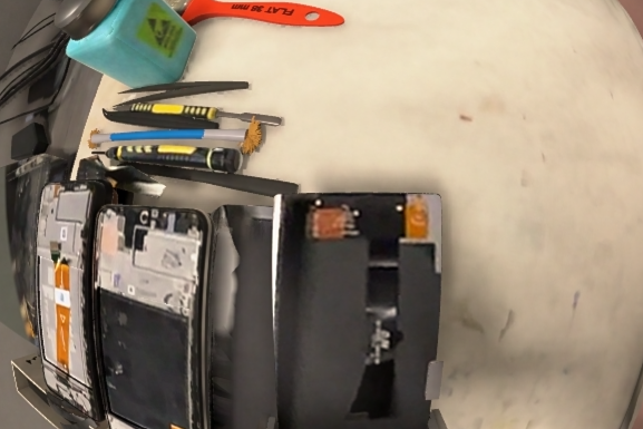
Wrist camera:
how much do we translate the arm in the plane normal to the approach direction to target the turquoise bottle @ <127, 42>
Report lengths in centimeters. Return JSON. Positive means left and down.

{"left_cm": 12.0, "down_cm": -18.4}

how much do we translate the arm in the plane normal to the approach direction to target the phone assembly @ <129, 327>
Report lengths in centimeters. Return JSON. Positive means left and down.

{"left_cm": 11.3, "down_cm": -3.3}

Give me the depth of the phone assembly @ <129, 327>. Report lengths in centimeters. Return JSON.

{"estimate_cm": 12.6}

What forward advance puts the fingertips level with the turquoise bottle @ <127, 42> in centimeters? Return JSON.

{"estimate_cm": 5.0}

